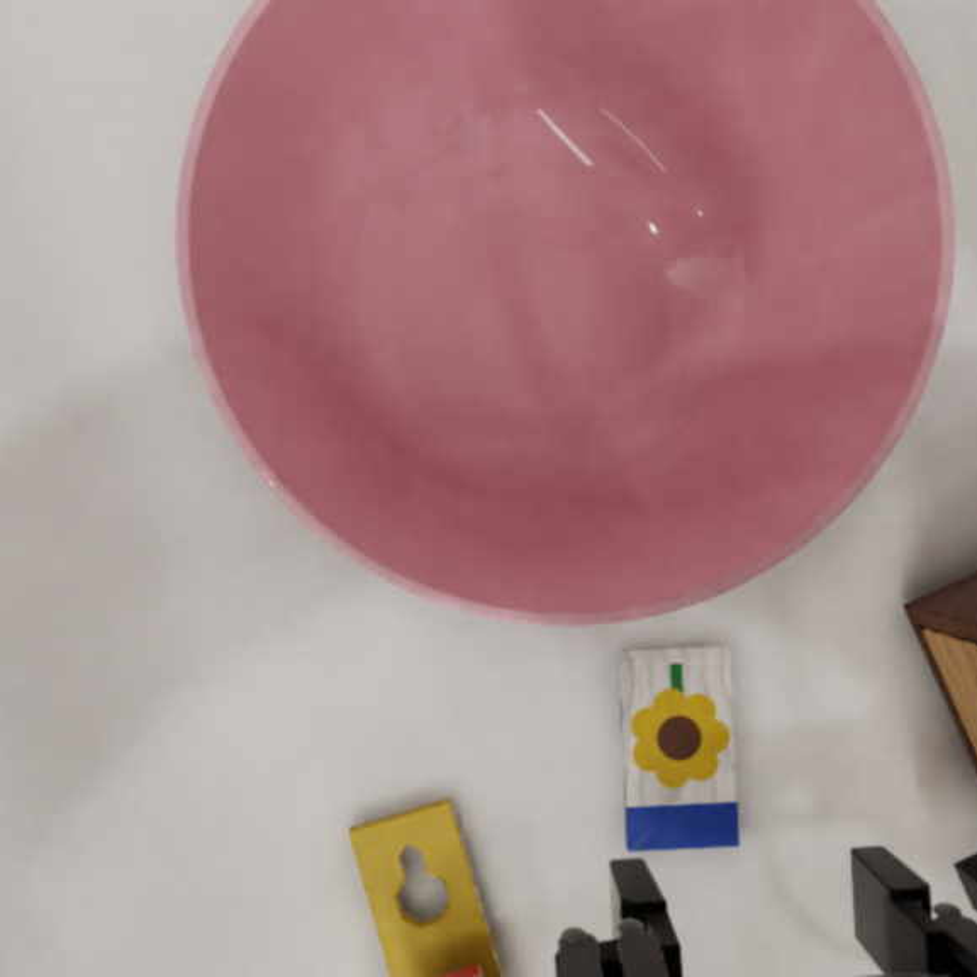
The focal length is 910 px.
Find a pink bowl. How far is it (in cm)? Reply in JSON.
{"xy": [675, 370], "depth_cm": 23.7}
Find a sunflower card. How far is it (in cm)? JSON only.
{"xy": [697, 726], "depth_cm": 24.4}
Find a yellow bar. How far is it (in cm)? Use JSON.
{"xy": [374, 843], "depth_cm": 24.1}
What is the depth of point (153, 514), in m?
0.246
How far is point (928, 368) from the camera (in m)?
0.174
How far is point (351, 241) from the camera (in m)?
0.229
